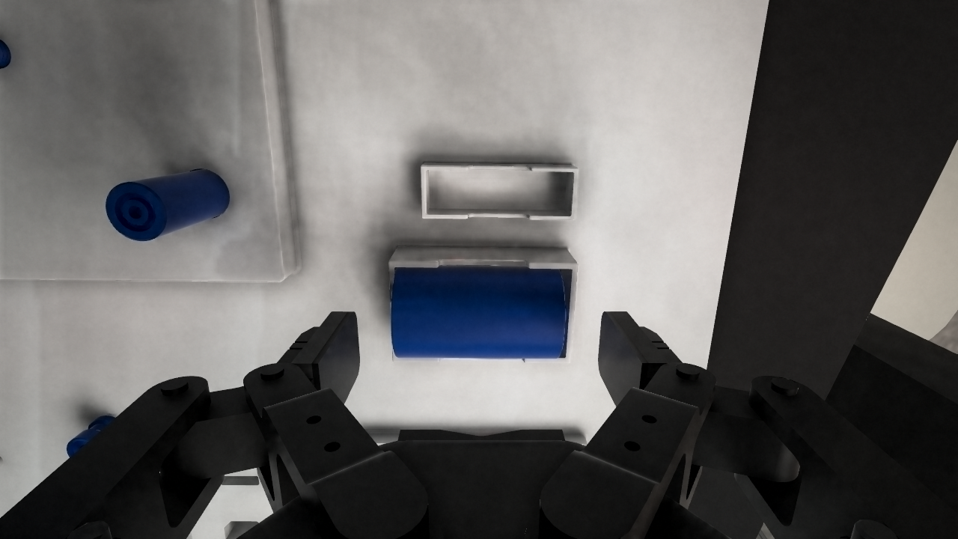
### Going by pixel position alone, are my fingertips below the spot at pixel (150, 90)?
yes

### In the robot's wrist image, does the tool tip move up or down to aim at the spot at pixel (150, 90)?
up

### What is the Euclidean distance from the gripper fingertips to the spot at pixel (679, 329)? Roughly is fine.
roughly 9 cm

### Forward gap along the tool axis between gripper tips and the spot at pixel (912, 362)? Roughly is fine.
roughly 21 cm

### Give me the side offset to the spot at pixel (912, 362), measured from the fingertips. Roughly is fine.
right by 36 cm

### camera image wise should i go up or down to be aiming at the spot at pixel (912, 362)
down

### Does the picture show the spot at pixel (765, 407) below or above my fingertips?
below

